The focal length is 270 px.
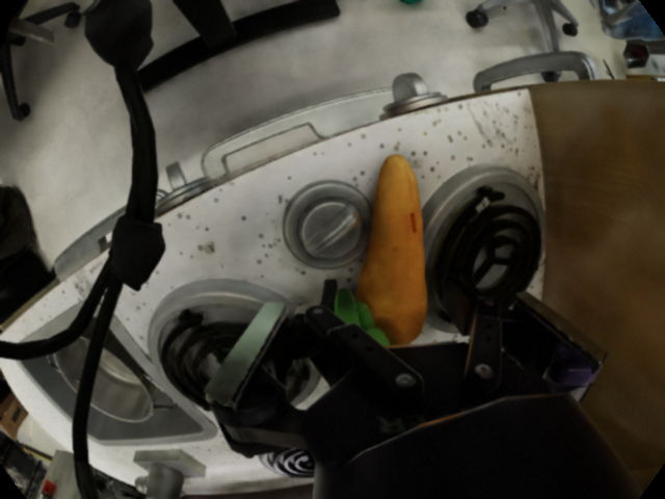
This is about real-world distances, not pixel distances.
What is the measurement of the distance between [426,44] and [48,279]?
145.0 cm

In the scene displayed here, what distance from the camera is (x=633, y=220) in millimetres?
94

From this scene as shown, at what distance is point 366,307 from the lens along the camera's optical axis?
14.7cm

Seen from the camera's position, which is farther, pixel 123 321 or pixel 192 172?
pixel 192 172

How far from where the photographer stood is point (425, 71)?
0.628 meters

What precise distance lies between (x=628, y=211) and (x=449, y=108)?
0.138 m

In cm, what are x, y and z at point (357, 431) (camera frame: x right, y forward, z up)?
(0.7, 5.9, -4.7)

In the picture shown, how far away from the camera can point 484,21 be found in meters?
0.529

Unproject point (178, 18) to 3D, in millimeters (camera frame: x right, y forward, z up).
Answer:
(-420, 464, 629)

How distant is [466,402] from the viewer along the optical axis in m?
0.063

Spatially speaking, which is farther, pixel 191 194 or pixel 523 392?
pixel 191 194

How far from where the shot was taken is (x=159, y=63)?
1.580 feet

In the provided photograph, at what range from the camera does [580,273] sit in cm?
15.8

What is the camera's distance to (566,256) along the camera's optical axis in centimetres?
17.0

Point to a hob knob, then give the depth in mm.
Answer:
(317,227), 145 mm

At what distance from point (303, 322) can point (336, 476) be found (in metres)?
0.080

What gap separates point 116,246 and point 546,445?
0.105 meters

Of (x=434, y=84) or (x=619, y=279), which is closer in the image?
(x=619, y=279)

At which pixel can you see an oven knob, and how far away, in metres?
(408, 81), 0.167 metres
